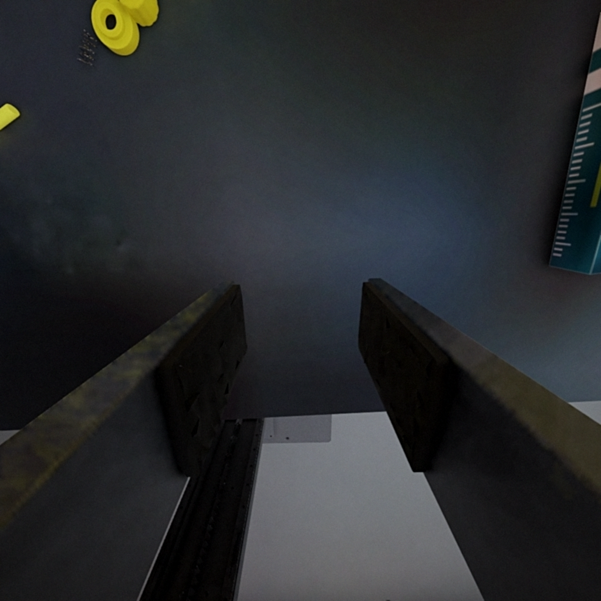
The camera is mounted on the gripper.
### Which is the more faraway one, the yellow ring at 115,41 or point 51,549?
the yellow ring at 115,41

### What's the z-distance of point 221,532 from the camera? Measure in inches. No need to be exact. Say it as you would aloud.
eighteen inches

### Compute the depth of point 575,157 in camera coordinates. Measure in inches. No need to be exact. Say it as you would aloud.
six inches

### What's nearer the camera in this picture, point 188,590 or point 331,499?
point 188,590

### Need to know if point 357,488 is further from the camera than point 371,335.
yes

